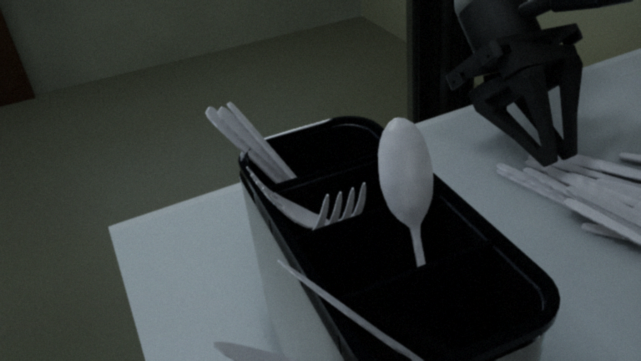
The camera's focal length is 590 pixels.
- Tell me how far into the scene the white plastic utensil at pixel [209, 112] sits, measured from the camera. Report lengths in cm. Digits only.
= 31.8
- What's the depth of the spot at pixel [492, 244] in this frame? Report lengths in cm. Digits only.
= 25.3
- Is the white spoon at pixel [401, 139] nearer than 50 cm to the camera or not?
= Yep.
